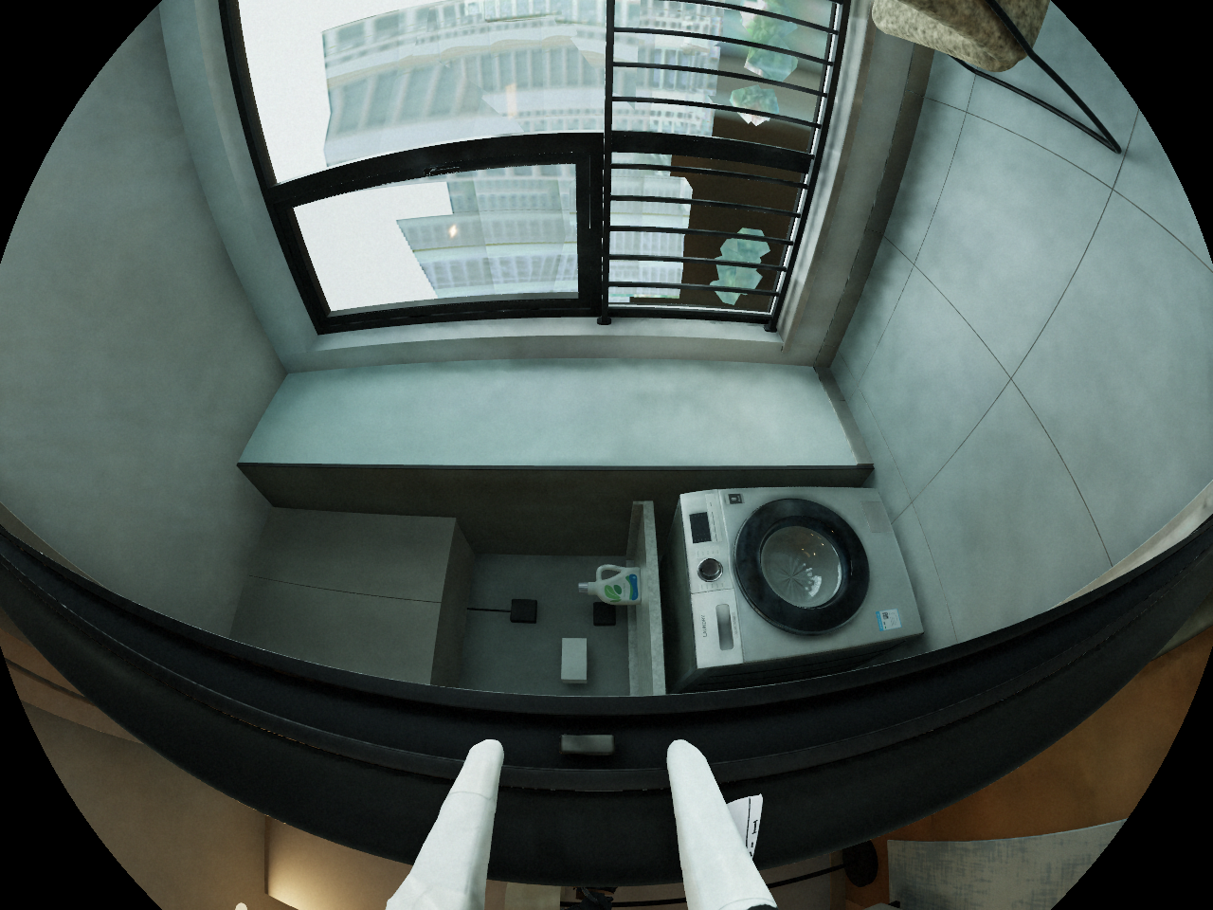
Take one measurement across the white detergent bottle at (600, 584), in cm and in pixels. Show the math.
Physical size ≈ 25.0 cm
Endpoints: (578, 584), (640, 584)
Size in the image = 640 - 578 = 62 px
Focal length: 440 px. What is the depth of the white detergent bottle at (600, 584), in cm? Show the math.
Distance from the camera = focal length · physical size / size in the image = 440 · 25.0 / 62 = 177.4 cm
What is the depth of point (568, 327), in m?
1.841
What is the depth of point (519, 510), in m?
1.745
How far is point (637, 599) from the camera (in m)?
1.675
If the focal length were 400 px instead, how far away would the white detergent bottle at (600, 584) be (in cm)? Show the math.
Distance from the camera = focal length · physical size / size in the image = 400 · 25.0 / 62 = 161.3 cm
